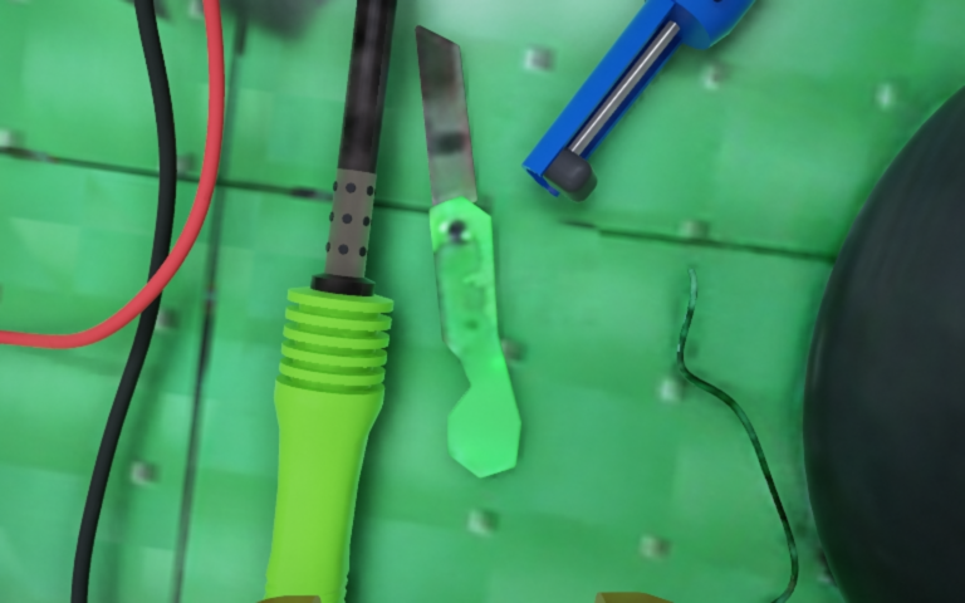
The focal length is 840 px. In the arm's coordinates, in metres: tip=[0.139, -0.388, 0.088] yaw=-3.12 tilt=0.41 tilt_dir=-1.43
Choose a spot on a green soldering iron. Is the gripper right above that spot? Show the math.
Green soldering iron: at (342, 324)
Where the gripper would land: (483, 434)
Offset right in the image ≈ -0.031 m
Offset up in the image ≈ 0.030 m
Image right, in the arm's axes = (cos(yaw), sin(yaw)) = (cos(-3.12), sin(-3.12)) = (-1.000, -0.022)
Image up, in the arm's axes = (-sin(yaw), cos(yaw)) = (0.022, -1.000)
Move = offset right · image right + offset up · image up = -0.031 · (-1.000, -0.022) + 0.030 · (0.022, -1.000) = (0.032, -0.029) m
Goal = tip + move = (0.139, -0.388) + (0.032, -0.029) = (0.171, -0.417) m
Length of the move = √(0.032² + (-0.029)²) = 0.043 m
Lined up (within 0.02 m)? 0.043 ≥ 0.02, so no
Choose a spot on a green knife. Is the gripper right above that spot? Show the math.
Green knife: at (456, 250)
Where the gripper would land: (483, 434)
Offset right in the image ≈ -0.006 m
Offset up in the image ≈ 0.047 m
Image right, in the arm's axes = (cos(yaw), sin(yaw)) = (cos(-3.12), sin(-3.12)) = (-1.000, -0.022)
Image up, in the arm's axes = (-sin(yaw), cos(yaw)) = (0.022, -1.000)
Move = offset right · image right + offset up · image up = -0.006 · (-1.000, -0.022) + 0.047 · (0.022, -1.000) = (0.007, -0.047) m
Goal = tip + move = (0.139, -0.388) + (0.007, -0.047) = (0.146, -0.435) m
Length of the move = √(0.007² + (-0.047)²) = 0.048 m
Lined up (within 0.02 m)? 0.048 ≥ 0.02, so no
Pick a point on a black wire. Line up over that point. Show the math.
Black wire: at (779, 508)
Where the gripper would land: (483, 434)
Offset right in the image ≈ 0.077 m
Offset up in the image ≈ -0.020 m
Image right, in the arm's axes = (cos(yaw), sin(yaw)) = (cos(-3.12), sin(-3.12)) = (-1.000, -0.022)
Image up, in the arm's axes = (-sin(yaw), cos(yaw)) = (0.022, -1.000)
Move = offset right · image right + offset up · image up = 0.077 · (-1.000, -0.022) + (-0.020) · (0.022, -1.000) = (-0.077, 0.018) m
Goal = tip + move = (0.139, -0.388) + (-0.077, 0.018) = (0.062, -0.370) m
Length of the move = √((-0.077)² + 0.018²) = 0.079 m
Lined up to begin with (within 0.02 m)? 0.079 ≥ 0.02, so no
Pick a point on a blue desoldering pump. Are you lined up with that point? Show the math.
Blue desoldering pump: at (586, 114)
Where the gripper would land: (483, 434)
Offset right in the image ≈ 0.026 m
Offset up in the image ≈ 0.078 m
Image right, in the arm's axes = (cos(yaw), sin(yaw)) = (cos(-3.12), sin(-3.12)) = (-1.000, -0.022)
Image up, in the arm's axes = (-sin(yaw), cos(yaw)) = (0.022, -1.000)
Move = offset right · image right + offset up · image up = 0.026 · (-1.000, -0.022) + 0.078 · (0.022, -1.000) = (-0.024, -0.079) m
Goal = tip + move = (0.139, -0.388) + (-0.024, -0.079) = (0.115, -0.467) m
Length of the move = √((-0.024)² + (-0.079)²) = 0.083 m
Lined up (within 0.02 m)? 0.083 ≥ 0.02, so no
